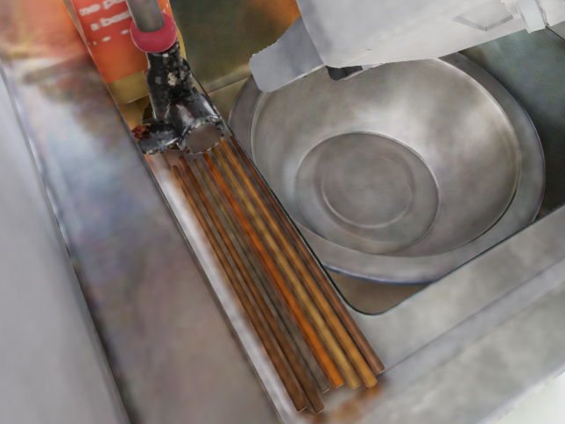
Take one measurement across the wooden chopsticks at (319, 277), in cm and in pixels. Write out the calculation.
Physical span ≈ 19.2 cm
Endpoints: (229, 138), (381, 372)
Span in the image = sqrt((381 - 229)^2 + (372 - 138)^2) = 279 px
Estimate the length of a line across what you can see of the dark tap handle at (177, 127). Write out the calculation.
Physical span ≈ 3.6 cm
Endpoints: (166, 111), (195, 154)
Span in the image = sqrt((195 - 166)^2 + (154 - 111)^2) = 52 px
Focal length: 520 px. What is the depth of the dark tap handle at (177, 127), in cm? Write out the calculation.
Depth = focal length * physical span / span in the image = 520 * 3.6 / 52 = 36.0 cm
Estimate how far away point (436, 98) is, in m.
0.589
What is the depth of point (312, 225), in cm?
55.6
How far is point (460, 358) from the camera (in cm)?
29.4
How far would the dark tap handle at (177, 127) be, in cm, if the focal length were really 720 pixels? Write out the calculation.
Depth = focal length * physical span / span in the image = 720 * 3.6 / 52 = 49.8 cm
